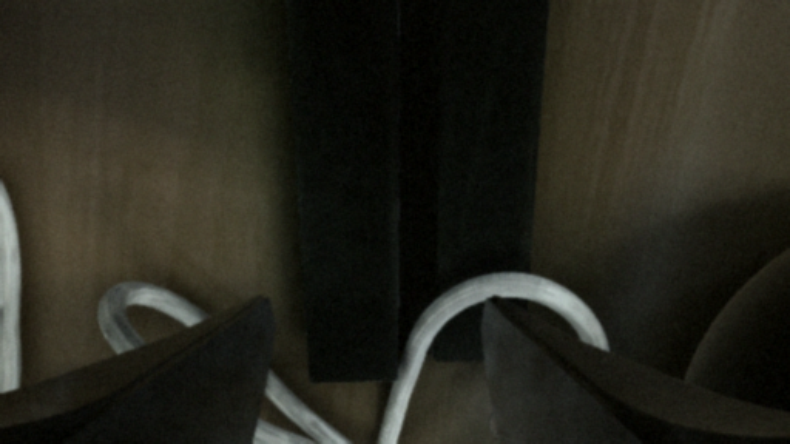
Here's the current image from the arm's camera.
> Tell me how much farther the gripper must advance to line up with the thin white cord located at (571, 309).
1.1 cm forward.
> Say how far the tool tip is from the point at (59, 76).
Close to 10.5 cm.
> From the wrist camera, does the thin white cord located at (571, 309) show up left or right of the gripper?
Right for the thin white cord located at (571, 309).
> What about the point at (653, 309), within 5 cm of the jaw tips? (Y/N)
N
> After a 7 cm push forward along its pointing axis, is the end effector still shy of the point at (33, 159)? (Y/N)
N
